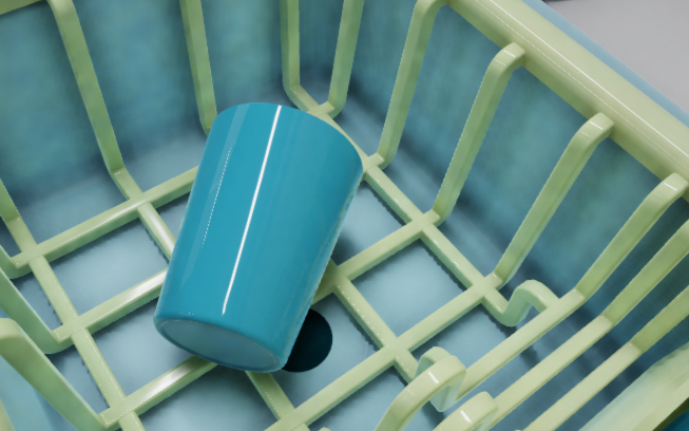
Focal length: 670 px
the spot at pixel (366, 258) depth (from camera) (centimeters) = 18.1
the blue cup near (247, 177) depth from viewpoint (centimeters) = 14.7
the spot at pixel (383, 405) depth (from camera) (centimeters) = 16.5
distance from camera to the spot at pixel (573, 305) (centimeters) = 15.9
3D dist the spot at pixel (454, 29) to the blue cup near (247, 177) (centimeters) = 6.9
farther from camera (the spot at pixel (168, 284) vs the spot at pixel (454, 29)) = spot at pixel (454, 29)
